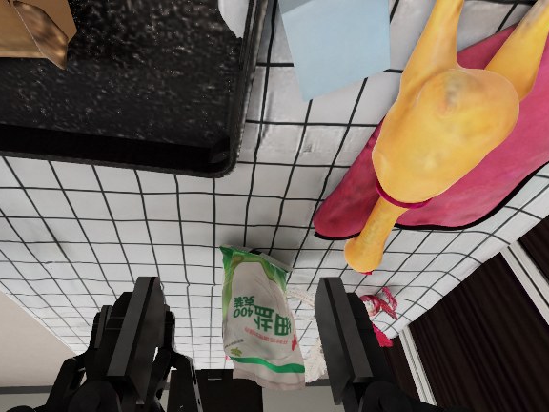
Question: depth check: the orange rubber chicken at (436, 136) vs the spot at pixel (335, 221), which is farther
Answer: The spot at pixel (335, 221).

Question: depth check: the spot at pixel (132, 369) vs the spot at pixel (182, 12), which is farther
Answer: The spot at pixel (182, 12).

Question: depth check: the spot at pixel (322, 307) vs the spot at pixel (406, 176), which is farther
Answer: The spot at pixel (406, 176).

Question: depth check: the spot at pixel (303, 368) vs the spot at pixel (316, 92), which is farther
Answer: The spot at pixel (303, 368).

Question: How distant is the spot at pixel (406, 176) from the orange rubber chicken at (436, 136)? Give it in inches.
Answer: About 1.4in.

Question: Determine the distance from the spot at pixel (322, 307) to the spot at pixel (335, 221). Give it in inches.
Answer: About 8.9in.

